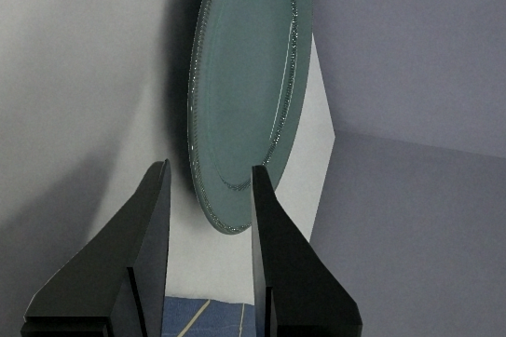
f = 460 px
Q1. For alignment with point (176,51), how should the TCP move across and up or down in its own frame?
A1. left: 0.020 m; up: 0.035 m

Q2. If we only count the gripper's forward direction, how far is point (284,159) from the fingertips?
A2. 0.179 m

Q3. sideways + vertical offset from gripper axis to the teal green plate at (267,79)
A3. right: 0.036 m; down: 0.025 m

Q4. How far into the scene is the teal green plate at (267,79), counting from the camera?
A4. 0.367 m

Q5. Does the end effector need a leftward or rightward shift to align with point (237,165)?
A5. right

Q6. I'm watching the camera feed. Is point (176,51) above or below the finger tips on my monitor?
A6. above

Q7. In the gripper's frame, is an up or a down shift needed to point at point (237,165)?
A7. down

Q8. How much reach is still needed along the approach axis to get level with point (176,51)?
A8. 0.070 m

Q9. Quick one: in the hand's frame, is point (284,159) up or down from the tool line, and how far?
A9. down: 0.096 m

